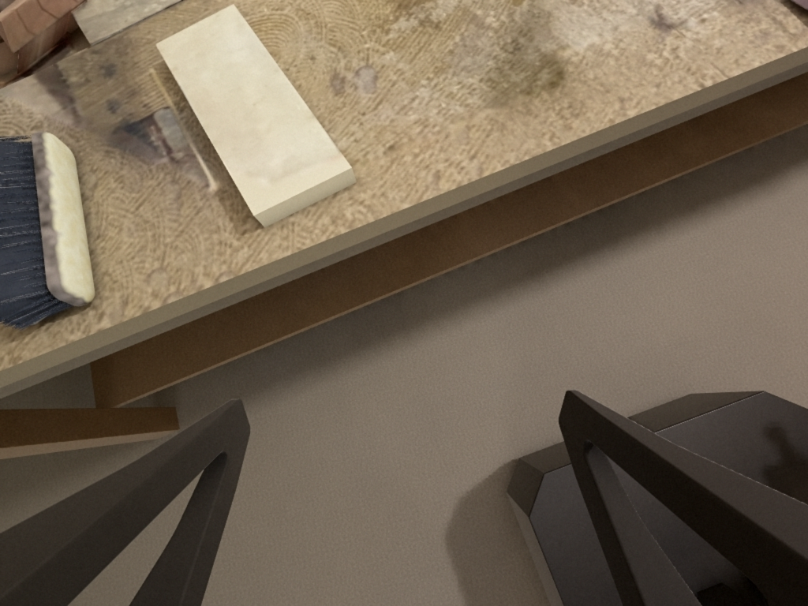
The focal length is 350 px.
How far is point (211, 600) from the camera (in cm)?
90.3
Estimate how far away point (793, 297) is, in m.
1.006
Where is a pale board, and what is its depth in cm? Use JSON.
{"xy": [253, 99], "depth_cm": 32.6}
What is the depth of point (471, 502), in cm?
92.2
